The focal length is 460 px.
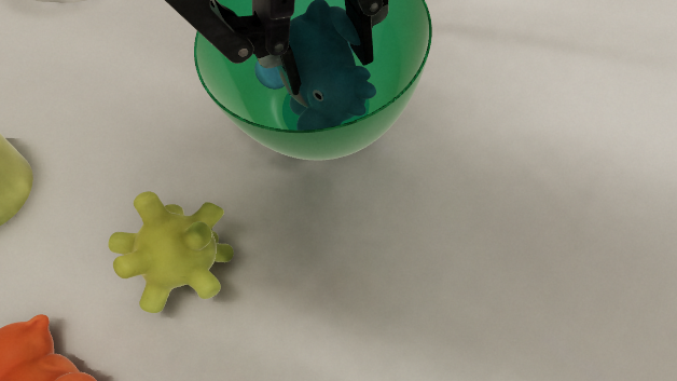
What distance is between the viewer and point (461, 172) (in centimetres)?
33.0

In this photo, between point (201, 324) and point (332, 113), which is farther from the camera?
point (201, 324)

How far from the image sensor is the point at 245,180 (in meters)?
0.345

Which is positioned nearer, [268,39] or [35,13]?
[268,39]

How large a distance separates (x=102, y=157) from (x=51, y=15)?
18.7 centimetres

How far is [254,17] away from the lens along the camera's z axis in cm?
24.1

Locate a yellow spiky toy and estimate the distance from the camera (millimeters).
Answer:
(185, 243), 266 millimeters

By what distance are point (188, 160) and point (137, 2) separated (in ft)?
0.637

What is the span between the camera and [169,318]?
30.4 centimetres

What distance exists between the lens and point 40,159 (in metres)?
0.372

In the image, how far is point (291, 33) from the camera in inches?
10.71

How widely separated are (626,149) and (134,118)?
379mm

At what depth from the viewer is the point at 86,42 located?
42.5cm

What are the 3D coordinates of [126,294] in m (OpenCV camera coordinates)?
(-0.145, 0.071, 0.315)

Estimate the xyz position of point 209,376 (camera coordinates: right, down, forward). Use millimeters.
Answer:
(-80, 115, 286)

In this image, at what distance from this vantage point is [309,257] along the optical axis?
1.029ft

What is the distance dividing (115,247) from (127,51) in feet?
0.707

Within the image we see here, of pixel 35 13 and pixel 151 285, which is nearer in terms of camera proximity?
pixel 151 285
